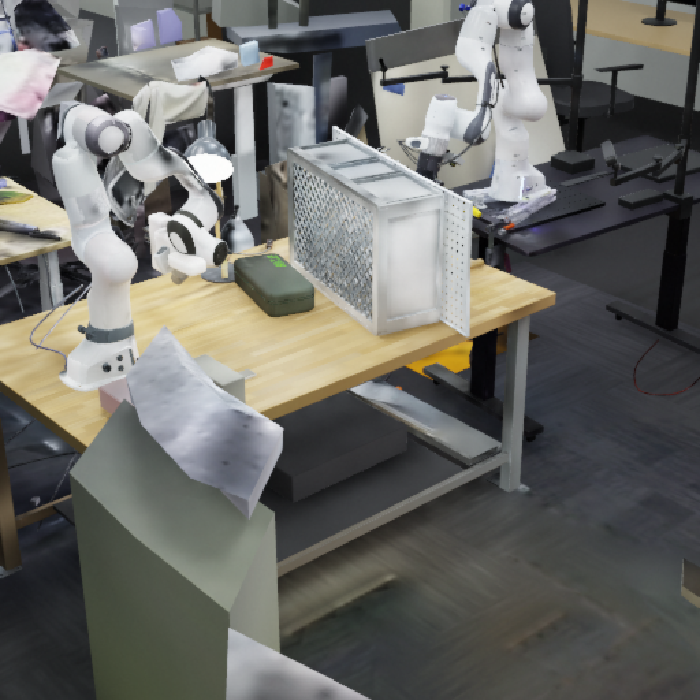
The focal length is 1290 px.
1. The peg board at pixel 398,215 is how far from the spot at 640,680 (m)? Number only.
1.42
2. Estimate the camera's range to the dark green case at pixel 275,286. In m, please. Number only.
3.80
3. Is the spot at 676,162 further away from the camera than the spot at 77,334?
Yes
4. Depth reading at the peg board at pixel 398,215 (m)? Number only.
3.54
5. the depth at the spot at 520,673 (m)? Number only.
3.50
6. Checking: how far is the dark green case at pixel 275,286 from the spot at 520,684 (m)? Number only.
1.32
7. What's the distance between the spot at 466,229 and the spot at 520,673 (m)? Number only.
1.22
